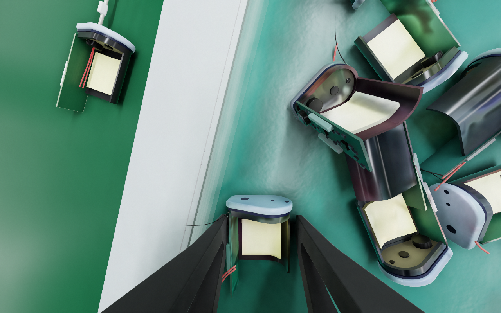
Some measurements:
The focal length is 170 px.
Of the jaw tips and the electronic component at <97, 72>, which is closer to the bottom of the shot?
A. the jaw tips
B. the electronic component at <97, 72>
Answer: A. the jaw tips
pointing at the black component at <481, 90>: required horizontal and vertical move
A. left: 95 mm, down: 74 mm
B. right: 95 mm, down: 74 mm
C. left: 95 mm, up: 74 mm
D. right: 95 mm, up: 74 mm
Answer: D. right: 95 mm, up: 74 mm
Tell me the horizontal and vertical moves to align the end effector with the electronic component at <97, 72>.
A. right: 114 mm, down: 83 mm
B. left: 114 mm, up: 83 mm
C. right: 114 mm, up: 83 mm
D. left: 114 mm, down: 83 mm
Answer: B. left: 114 mm, up: 83 mm
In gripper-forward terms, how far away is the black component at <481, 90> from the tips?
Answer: 7 mm.
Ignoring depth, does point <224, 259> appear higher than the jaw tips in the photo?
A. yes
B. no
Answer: B. no
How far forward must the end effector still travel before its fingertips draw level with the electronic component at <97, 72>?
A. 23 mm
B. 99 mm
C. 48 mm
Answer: C. 48 mm
